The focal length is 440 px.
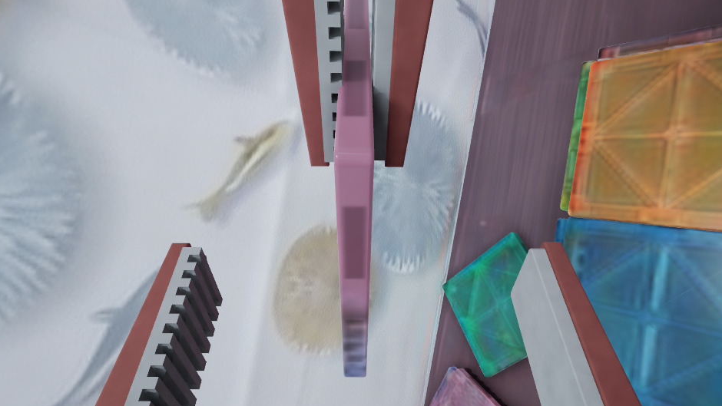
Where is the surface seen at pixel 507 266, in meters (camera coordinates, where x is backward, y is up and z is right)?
(-0.307, -0.045, 0.103)

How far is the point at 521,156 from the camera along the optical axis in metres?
0.32

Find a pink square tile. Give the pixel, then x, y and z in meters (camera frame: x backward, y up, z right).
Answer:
(355,269), at (-0.082, -0.012, -0.001)

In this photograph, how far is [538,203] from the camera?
304 mm

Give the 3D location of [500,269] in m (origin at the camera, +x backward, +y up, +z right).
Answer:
(-0.311, -0.047, 0.099)

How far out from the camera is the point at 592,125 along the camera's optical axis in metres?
0.20

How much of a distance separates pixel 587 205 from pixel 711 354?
0.07 metres

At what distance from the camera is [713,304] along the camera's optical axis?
0.528 ft

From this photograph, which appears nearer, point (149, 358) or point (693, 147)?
point (149, 358)

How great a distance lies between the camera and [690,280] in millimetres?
167

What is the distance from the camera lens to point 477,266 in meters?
0.33

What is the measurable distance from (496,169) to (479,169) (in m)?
0.01

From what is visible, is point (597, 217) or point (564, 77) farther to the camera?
point (564, 77)

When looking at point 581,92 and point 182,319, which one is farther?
point 581,92

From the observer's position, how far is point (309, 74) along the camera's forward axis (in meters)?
0.08

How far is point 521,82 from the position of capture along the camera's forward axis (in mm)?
328

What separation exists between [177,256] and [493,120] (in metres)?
0.30

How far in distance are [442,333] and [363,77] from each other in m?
0.30
